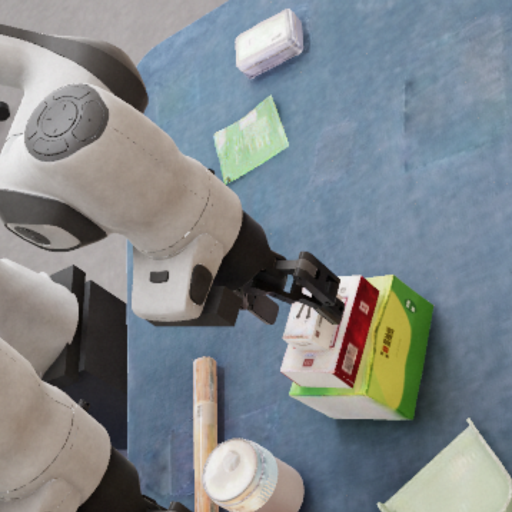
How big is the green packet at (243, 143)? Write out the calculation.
Actual span ≈ 9.8 cm
Edges: (218, 160), (280, 120)
Apparent span = sqrt((280 - 218)^2 + (160 - 120)^2) = 74 px
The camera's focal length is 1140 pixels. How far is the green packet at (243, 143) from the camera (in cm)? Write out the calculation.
Distance from the camera = focal length * actual span / apparent span = 1140 * 9.8 / 74 = 151.0 cm
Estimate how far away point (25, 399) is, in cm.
77.4
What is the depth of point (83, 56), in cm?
94.2
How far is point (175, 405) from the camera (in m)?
1.339
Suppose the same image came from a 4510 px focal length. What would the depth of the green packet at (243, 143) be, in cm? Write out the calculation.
Distance from the camera = focal length * actual span / apparent span = 4510 * 9.8 / 74 = 597.3 cm
